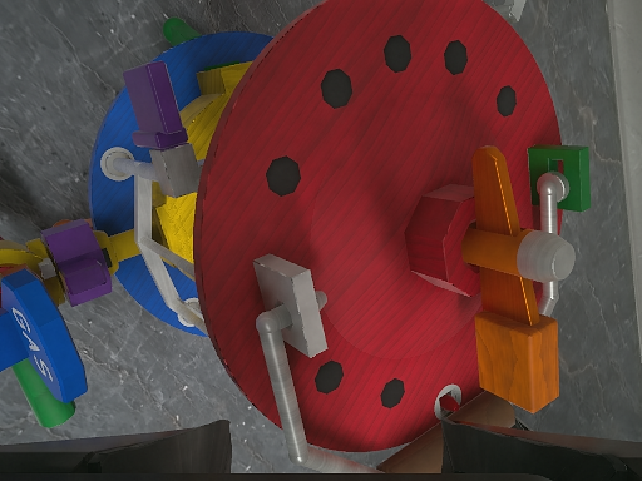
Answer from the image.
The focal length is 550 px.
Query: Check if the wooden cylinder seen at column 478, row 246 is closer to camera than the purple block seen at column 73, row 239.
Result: yes
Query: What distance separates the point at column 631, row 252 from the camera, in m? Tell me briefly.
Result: The point at column 631, row 252 sits about 0.681m away.
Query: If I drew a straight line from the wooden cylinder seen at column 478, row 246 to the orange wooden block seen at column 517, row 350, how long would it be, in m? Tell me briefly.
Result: Approximately 0.033m.
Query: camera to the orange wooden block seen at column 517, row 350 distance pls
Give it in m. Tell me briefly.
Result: It's 0.162m away.
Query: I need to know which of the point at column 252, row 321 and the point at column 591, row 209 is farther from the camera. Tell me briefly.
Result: The point at column 591, row 209 is further away.
